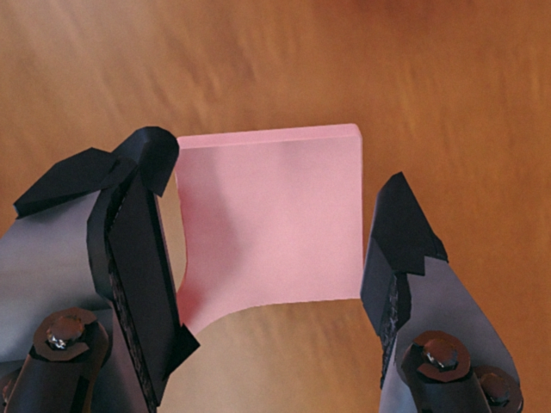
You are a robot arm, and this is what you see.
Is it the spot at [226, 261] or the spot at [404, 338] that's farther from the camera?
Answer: the spot at [226, 261]
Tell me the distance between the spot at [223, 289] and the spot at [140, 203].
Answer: 0.042 metres
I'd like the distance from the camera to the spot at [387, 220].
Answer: 0.115 metres
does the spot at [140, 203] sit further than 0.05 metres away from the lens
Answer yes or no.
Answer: yes
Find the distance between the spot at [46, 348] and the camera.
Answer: 0.075 metres
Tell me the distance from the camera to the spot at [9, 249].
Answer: 0.083 metres
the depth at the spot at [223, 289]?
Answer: 0.133 metres
